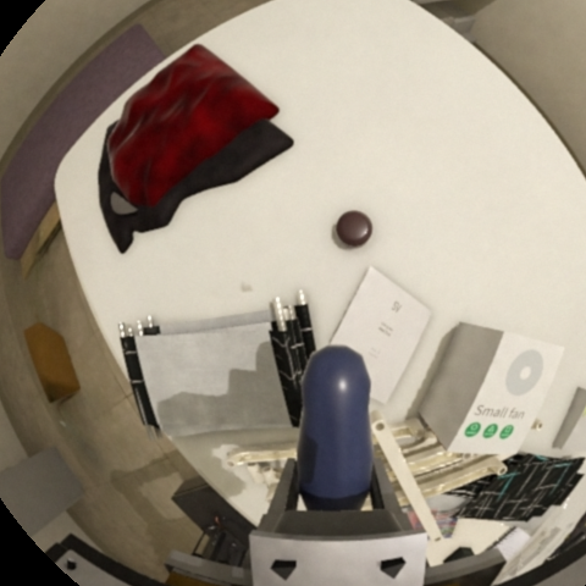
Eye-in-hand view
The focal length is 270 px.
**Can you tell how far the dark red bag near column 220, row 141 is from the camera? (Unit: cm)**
33.4

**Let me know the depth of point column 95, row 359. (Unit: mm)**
1288

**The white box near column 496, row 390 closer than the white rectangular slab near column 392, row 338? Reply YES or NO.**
YES

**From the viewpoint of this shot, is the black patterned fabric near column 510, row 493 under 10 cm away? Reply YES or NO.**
NO

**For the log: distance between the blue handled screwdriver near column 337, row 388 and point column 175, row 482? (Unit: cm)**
171.2

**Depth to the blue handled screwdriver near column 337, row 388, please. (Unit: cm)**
9.1

